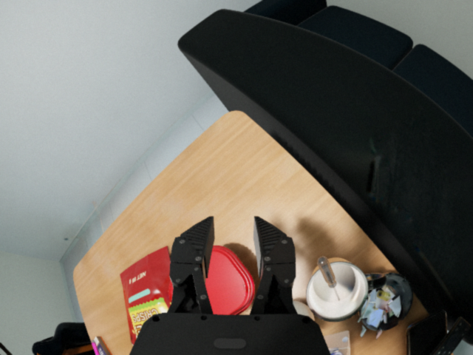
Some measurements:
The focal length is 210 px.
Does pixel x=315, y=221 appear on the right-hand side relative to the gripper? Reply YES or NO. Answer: YES
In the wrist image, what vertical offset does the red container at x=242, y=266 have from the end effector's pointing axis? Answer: 10.1 cm down
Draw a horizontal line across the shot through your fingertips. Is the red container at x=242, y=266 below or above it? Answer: below
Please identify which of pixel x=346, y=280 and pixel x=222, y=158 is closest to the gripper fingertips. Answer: pixel x=346, y=280
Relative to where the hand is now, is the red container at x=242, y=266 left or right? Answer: right
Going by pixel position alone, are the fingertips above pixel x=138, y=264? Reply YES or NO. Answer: YES
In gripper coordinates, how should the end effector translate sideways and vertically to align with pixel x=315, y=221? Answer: 13.4 cm right, 5.1 cm down
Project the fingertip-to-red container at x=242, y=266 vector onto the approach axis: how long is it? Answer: approximately 5.3 cm
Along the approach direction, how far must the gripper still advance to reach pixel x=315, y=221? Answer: approximately 10.0 cm
